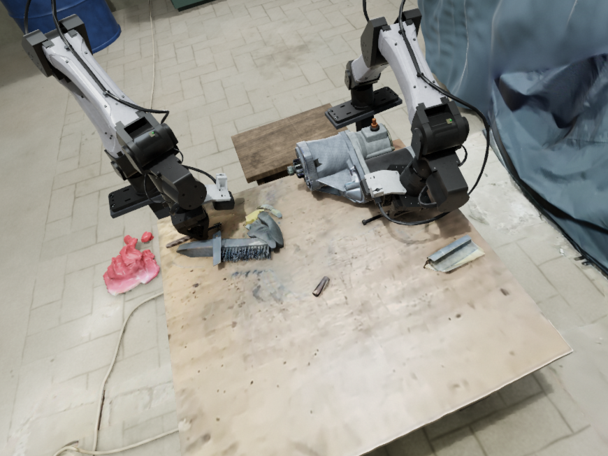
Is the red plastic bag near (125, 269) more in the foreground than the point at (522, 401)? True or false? false
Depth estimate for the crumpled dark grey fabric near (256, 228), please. The depth is 910 millimetres.
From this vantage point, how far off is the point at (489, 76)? Somewhere near 1523 millimetres.
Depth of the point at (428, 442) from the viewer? 1012 millimetres or so.
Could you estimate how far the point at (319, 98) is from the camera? 2075 millimetres, roughly.
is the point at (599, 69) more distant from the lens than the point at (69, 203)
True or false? false
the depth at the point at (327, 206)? It's about 937 millimetres away.
